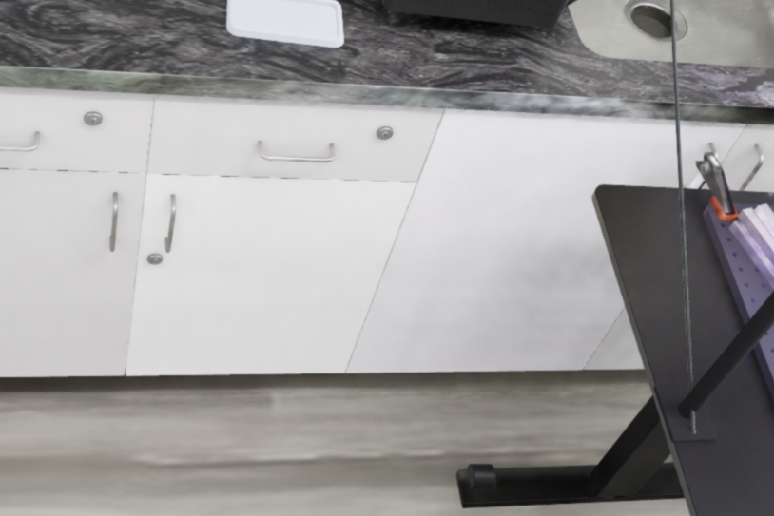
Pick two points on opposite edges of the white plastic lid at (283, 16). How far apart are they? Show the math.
Real span ≈ 15.8 cm
Edges: (227, 10), (342, 24)
Apparent span = √((342 - 227)² + (24 - 10)²) = 116 px
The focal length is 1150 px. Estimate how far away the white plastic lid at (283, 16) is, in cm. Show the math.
Depth = focal length × real span / apparent span = 1150 × 15.8 / 116 = 156.6 cm
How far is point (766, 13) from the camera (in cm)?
210.1
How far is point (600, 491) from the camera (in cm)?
217.6
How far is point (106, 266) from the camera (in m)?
1.78
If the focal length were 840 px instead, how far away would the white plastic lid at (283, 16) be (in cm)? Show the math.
Depth = focal length × real span / apparent span = 840 × 15.8 / 116 = 114.4 cm
